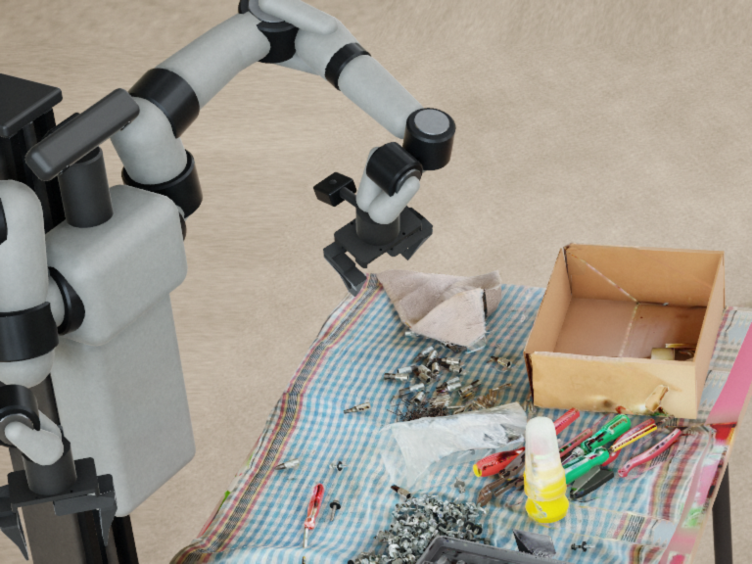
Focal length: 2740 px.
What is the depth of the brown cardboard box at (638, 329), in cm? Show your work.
True size ≈ 24.3 cm
Opposite edges: (533, 322), (716, 335)
Size in pixels = √((716 − 533)² + (335 − 322)²) = 183 px
Depth = focal length × true size / size in pixels = 2740 × 24.3 / 183 = 363.8 cm
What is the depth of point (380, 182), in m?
3.489
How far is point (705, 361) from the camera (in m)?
3.579
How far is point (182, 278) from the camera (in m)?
3.492
